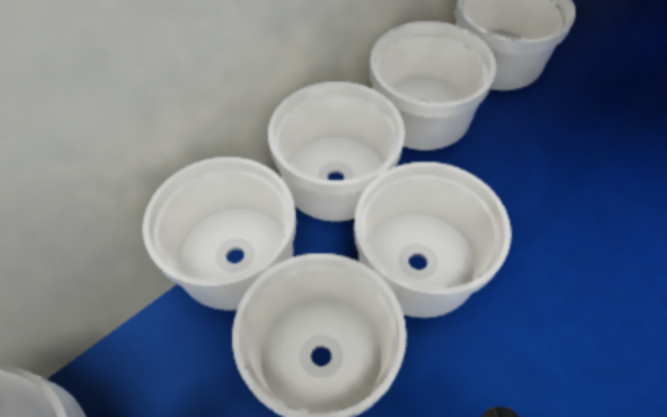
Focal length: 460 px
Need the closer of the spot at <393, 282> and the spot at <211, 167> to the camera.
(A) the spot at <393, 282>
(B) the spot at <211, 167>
A
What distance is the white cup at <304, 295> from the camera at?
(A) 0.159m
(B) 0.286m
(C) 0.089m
A
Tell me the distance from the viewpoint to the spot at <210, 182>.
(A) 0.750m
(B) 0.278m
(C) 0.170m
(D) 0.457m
C
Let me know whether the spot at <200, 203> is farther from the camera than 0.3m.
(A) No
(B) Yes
A
